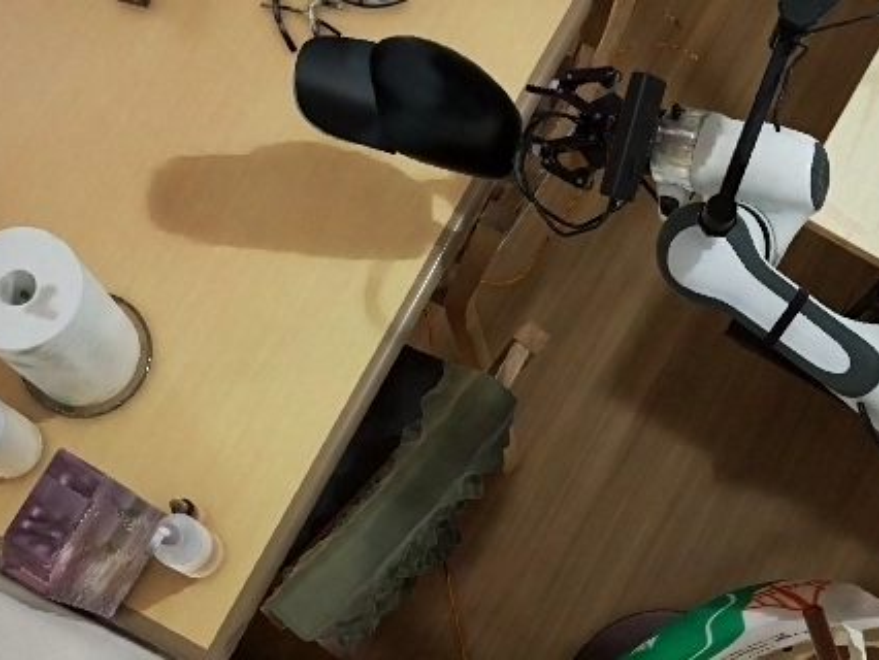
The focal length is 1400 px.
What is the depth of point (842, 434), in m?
2.552
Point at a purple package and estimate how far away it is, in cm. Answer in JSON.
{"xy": [95, 564], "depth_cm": 152.0}
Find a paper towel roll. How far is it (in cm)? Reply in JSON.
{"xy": [42, 339], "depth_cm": 149.0}
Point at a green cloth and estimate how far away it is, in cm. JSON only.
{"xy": [411, 512], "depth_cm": 161.9}
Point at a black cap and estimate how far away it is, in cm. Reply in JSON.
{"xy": [405, 79], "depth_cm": 152.5}
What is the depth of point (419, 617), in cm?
245.4
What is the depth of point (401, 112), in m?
1.527
